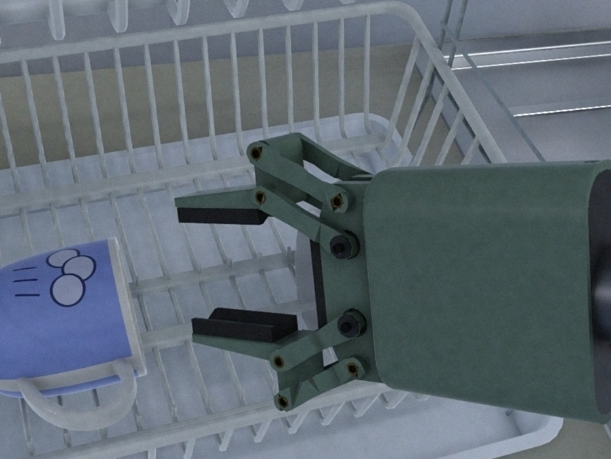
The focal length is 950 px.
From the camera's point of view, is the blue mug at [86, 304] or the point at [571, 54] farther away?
the point at [571, 54]
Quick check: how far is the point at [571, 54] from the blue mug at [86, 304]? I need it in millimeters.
635 millimeters
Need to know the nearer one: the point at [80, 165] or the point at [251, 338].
the point at [251, 338]
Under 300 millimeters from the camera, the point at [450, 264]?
no
